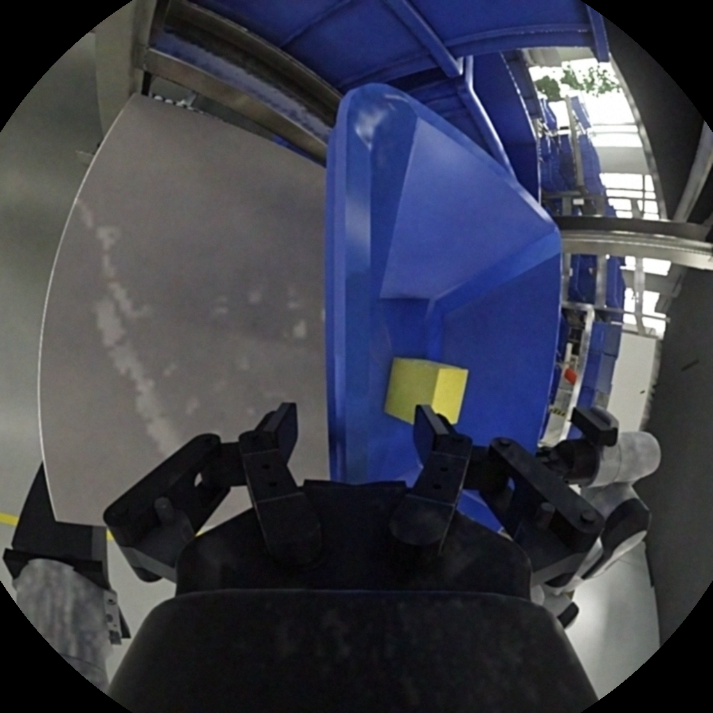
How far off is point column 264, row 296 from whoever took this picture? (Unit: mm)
Maybe 333 millimeters.
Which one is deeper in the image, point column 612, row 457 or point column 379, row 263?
Point column 612, row 457 is more distant.
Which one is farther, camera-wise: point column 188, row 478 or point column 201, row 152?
Probably point column 201, row 152.
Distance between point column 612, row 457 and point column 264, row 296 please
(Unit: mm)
I'd say 544 millimeters.
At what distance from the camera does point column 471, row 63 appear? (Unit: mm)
The depth is 211 millimeters.
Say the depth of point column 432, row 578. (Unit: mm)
45 millimeters or so.
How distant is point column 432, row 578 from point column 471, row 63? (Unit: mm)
I get 467 millimeters.
